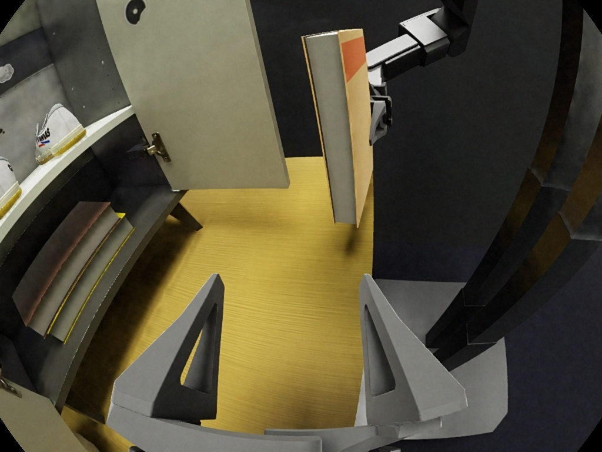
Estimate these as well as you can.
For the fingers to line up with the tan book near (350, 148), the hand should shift 6.2 centimetres right.
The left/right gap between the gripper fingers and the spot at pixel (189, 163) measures 19.1 centimetres left.
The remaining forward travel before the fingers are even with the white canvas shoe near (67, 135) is 19.1 centimetres.
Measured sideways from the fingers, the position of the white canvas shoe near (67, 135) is 34.4 centimetres left.
